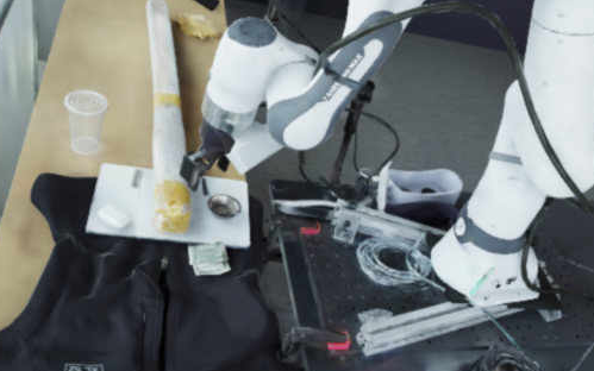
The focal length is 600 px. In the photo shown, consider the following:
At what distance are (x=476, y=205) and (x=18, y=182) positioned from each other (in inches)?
33.77

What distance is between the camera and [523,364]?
104.8 cm

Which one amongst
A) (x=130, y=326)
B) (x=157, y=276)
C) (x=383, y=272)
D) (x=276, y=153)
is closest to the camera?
(x=130, y=326)

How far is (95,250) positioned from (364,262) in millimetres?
495

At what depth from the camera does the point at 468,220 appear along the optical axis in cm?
104.7

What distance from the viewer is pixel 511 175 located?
99.0 centimetres

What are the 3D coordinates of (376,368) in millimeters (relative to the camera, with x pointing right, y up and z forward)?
(134, -308, 1001)

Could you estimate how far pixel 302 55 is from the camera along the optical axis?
0.93 meters

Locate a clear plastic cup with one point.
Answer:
[80, 134]

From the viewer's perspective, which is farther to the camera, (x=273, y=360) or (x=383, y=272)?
(x=383, y=272)

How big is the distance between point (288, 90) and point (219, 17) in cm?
110.9

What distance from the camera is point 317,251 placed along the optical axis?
1.16 m

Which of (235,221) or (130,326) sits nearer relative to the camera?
(130,326)

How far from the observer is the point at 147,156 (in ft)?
4.36

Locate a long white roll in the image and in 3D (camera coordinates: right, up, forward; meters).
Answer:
(167, 215), at (-0.235, -0.055, 1.104)

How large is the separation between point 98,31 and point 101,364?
103.9 centimetres

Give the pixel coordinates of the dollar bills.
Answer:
[208,255]

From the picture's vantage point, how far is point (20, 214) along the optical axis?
1121 millimetres

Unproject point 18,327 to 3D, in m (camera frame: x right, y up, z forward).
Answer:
(-0.414, -0.212, 0.912)

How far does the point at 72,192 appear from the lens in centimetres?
114.7
